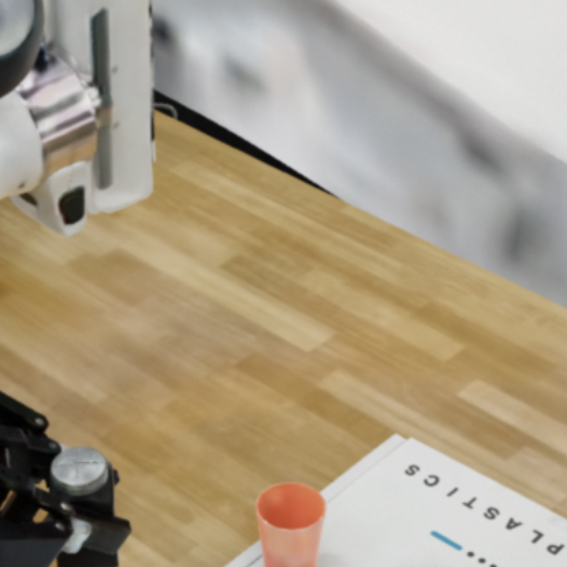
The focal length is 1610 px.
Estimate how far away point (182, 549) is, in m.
1.144
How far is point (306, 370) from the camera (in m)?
1.284
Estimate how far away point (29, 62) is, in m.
0.966
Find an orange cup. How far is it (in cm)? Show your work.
Pixel: (286, 558)
Endpoints: (259, 534), (322, 534)
Size in pixels = 322 - 259 = 63 px
Real size: about 3.6 cm
Distance = focal length * real size / size in pixels = 1610 * 3.6 / 63 = 92.0 cm
